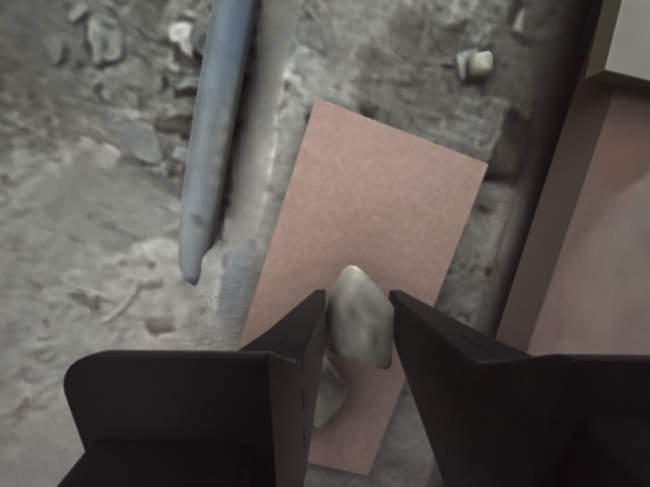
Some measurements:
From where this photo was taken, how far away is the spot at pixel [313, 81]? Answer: 0.140 meters
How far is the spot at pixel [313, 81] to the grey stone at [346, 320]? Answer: 0.118 meters
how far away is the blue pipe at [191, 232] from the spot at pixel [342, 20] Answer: 0.131 meters
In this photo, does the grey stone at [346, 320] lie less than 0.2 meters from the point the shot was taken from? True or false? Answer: true
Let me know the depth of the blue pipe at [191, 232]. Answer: 0.142 meters
